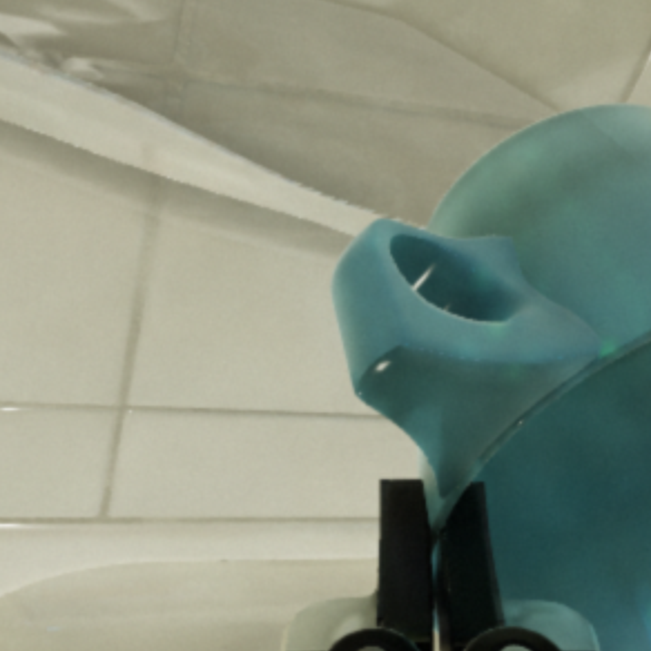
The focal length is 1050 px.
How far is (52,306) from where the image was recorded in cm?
28.4

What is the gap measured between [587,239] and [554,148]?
0.101ft

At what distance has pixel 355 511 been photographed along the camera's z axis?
1.230 feet

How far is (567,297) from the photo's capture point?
141 millimetres

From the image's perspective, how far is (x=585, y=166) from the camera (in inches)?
6.49

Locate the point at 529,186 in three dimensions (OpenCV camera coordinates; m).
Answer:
(0.033, -0.022, 0.168)

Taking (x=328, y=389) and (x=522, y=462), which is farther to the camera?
(x=328, y=389)

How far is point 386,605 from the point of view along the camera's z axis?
131mm

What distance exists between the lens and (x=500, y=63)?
25.6 centimetres

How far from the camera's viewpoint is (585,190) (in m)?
0.159

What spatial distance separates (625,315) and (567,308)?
0.40 inches

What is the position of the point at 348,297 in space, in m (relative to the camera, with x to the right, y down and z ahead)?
(0.003, -0.003, 0.132)

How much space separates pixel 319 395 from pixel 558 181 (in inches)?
6.82

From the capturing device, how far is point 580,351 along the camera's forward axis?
128mm

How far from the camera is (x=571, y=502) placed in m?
0.208

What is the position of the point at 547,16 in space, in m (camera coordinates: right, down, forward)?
(0.052, -0.071, 0.249)

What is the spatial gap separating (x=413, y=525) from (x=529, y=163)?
65 millimetres

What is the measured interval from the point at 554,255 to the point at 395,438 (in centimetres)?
20.5

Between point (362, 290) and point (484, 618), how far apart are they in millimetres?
44
